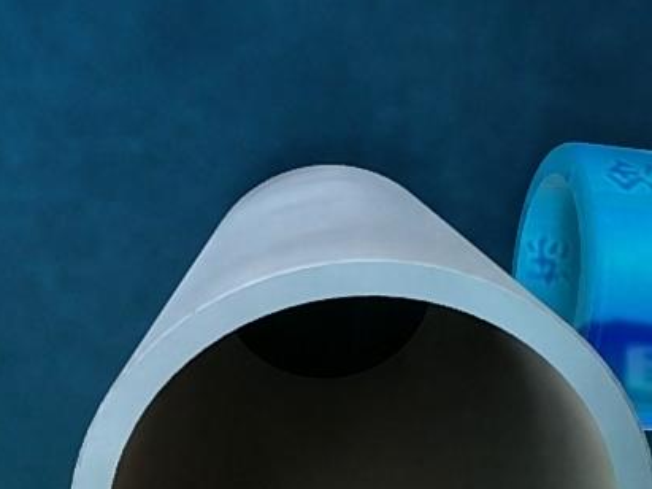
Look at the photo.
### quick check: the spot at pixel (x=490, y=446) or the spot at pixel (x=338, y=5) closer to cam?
The spot at pixel (x=490, y=446).

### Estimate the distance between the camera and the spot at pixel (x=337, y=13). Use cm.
15.4 cm.

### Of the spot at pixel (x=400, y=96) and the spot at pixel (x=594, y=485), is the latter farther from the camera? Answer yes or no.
No.

